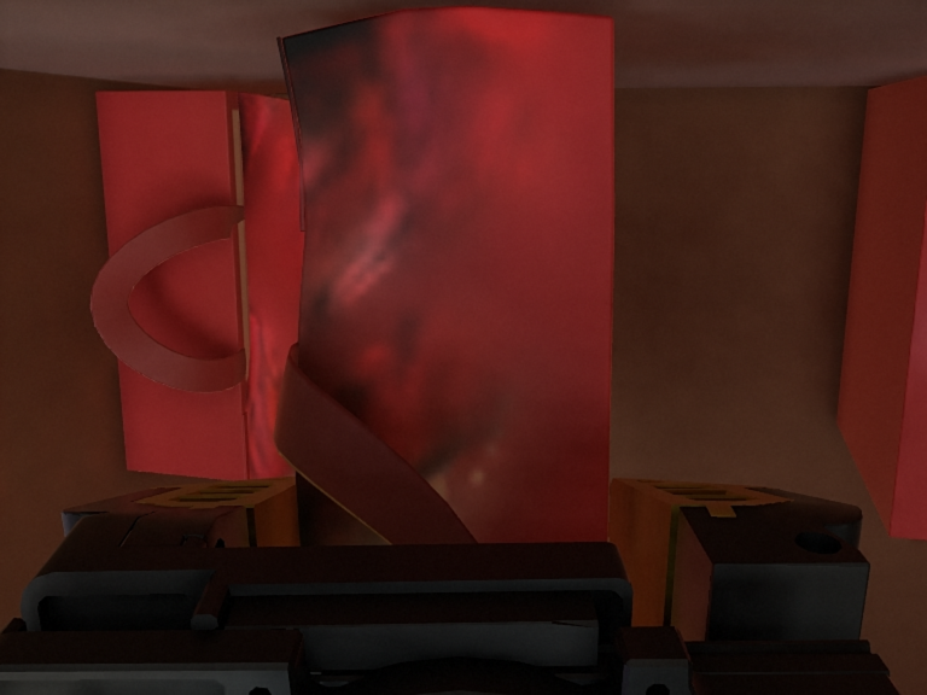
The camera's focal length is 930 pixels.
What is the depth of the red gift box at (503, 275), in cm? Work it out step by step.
Physical size ≈ 5.4 cm
Endpoints: (302, 274), (613, 277)
Size in the image = √((613 − 302)² + (277 − 274)²) = 311 px
Distance from the camera = focal length × physical size ÷ size in the image = 930 × 5.4 ÷ 311 = 16.1 cm
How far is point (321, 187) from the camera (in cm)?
15.9
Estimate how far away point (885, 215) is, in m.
0.370
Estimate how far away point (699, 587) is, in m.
0.123
